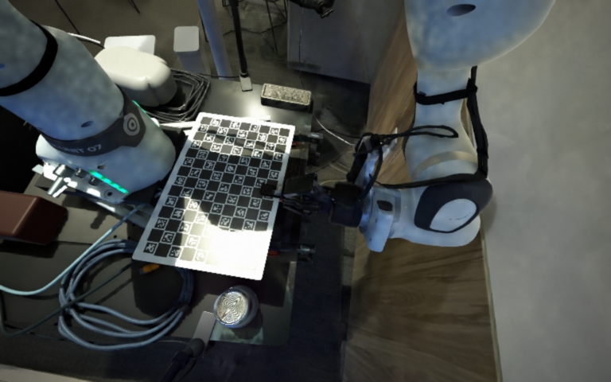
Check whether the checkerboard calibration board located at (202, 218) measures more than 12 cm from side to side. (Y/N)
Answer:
Y
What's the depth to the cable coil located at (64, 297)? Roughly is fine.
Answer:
41 cm
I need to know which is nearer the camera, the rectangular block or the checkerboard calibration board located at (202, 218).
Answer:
the checkerboard calibration board
